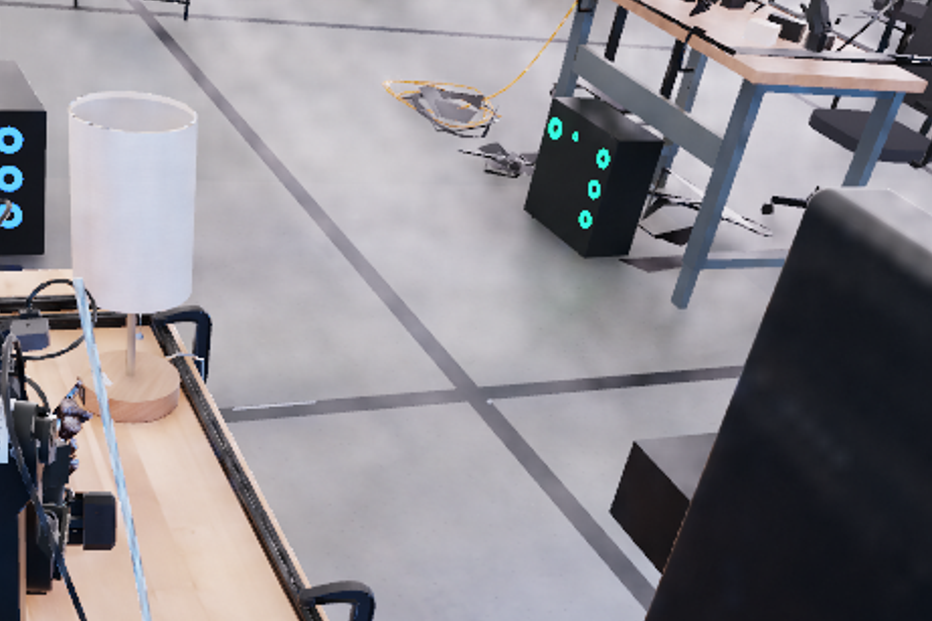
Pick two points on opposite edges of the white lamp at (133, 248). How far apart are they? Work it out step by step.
Real size ≈ 43.8 cm
Opposite edges: (133, 91), (133, 422)
Size in pixels = 422 − 91 = 331 px
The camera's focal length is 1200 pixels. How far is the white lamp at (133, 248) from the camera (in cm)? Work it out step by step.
Distance = focal length × real size / size in pixels = 1200 × 43.8 / 331 = 158.8 cm
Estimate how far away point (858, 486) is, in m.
0.370
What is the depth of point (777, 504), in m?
0.403
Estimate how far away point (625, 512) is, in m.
0.535
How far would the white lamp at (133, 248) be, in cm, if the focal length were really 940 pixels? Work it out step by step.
Distance = focal length × real size / size in pixels = 940 × 43.8 / 331 = 124.4 cm
